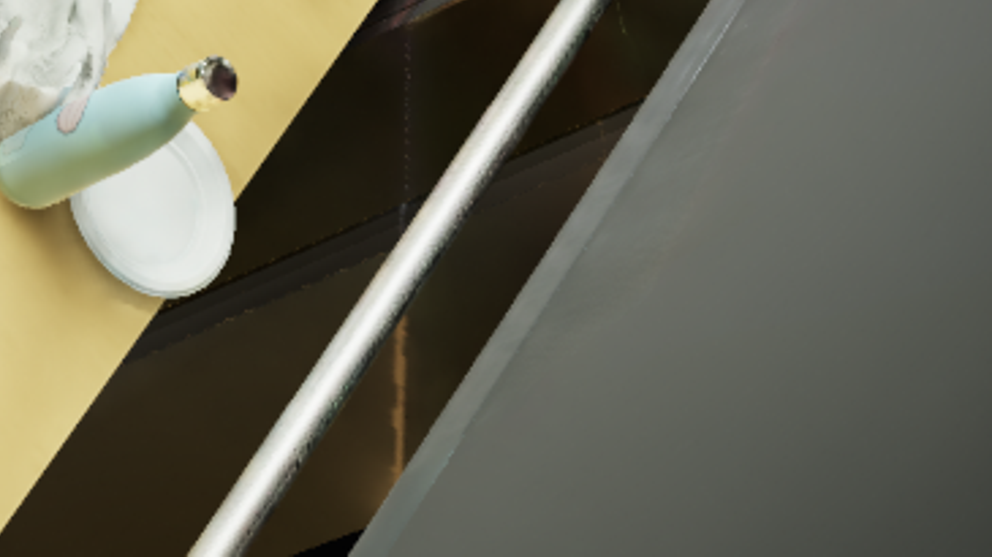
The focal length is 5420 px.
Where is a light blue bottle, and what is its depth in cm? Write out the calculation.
Location: (85, 137)
Endpoints: (75, 100), (113, 176)
Size in the image = sqrt((113 - 75)**2 + (176 - 100)**2) = 85 px
Actual size ~ 6.7 cm
Distance from the camera = focal length * actual size / size in the image = 5420 * 6.7 / 85 = 427.2 cm
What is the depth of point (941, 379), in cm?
335.8
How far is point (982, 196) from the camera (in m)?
3.542
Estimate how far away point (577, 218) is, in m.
4.039
